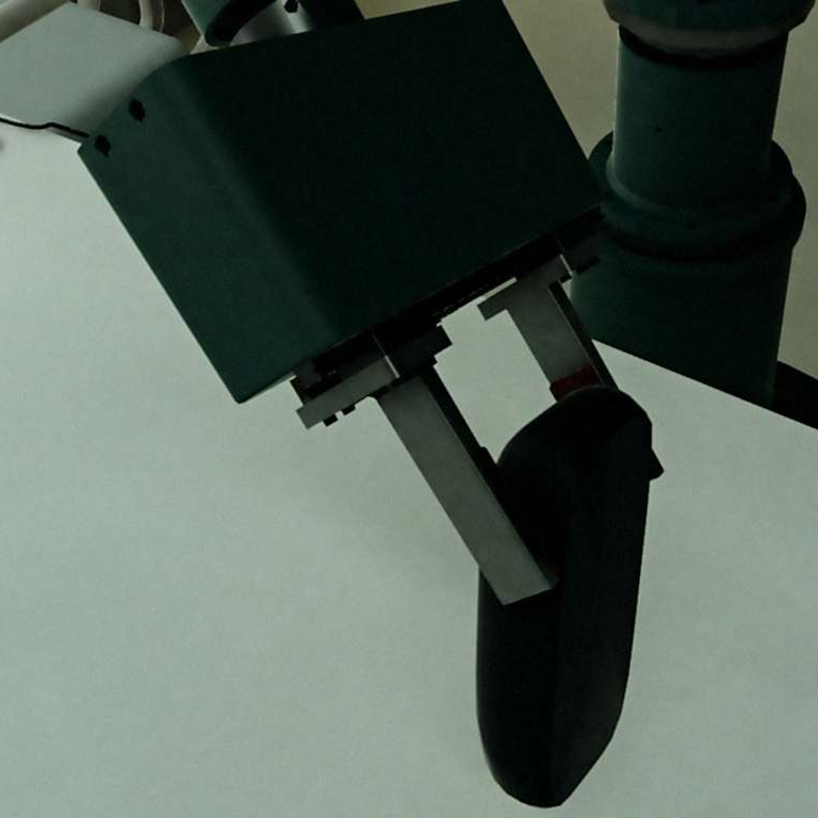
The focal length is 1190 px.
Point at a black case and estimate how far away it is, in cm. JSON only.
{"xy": [595, 535], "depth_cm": 33.2}
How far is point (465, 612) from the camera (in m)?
0.508
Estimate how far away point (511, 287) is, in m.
0.368
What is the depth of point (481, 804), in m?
0.450
